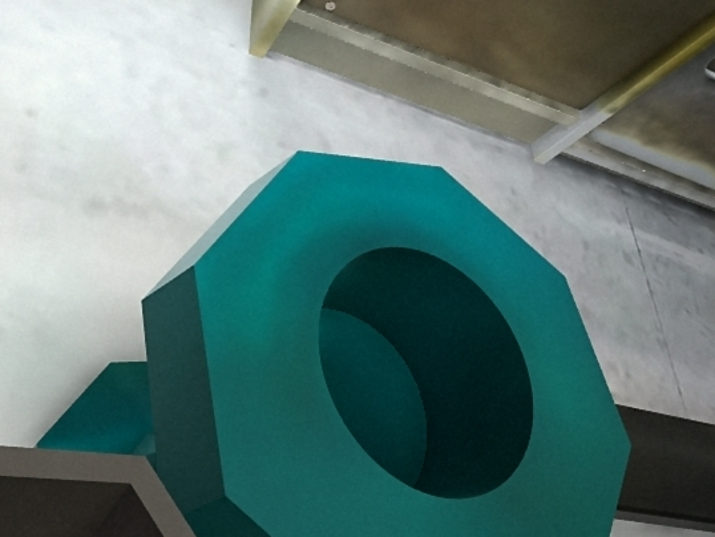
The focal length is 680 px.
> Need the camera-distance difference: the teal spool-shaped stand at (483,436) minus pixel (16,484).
13.3cm.
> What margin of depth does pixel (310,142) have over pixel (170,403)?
33.8cm.
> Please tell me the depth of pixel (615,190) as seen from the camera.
67.3cm.
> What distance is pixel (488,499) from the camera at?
17.0cm.
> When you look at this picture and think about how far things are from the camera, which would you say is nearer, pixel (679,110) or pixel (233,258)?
Pixel (233,258).
